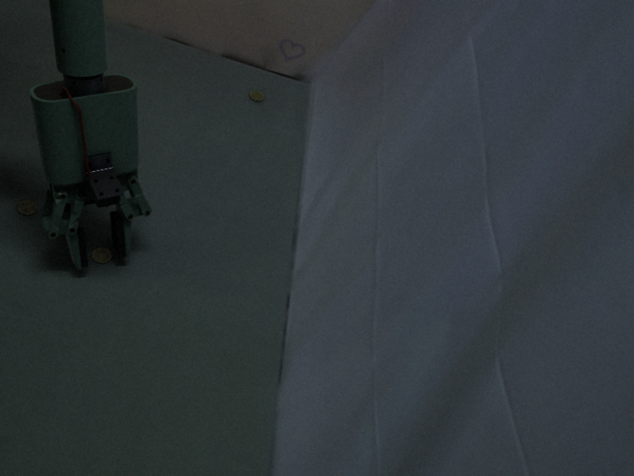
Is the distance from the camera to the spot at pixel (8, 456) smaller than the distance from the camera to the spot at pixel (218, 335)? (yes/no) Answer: yes
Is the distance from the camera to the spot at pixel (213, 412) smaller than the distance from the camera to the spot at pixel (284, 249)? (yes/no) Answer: yes
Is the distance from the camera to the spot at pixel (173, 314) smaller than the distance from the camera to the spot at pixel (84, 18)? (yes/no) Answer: no
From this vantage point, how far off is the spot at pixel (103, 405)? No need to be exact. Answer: 0.74 m
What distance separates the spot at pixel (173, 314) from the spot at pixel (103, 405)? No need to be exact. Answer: 0.13 m
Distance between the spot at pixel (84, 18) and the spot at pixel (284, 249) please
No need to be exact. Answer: 0.38 m
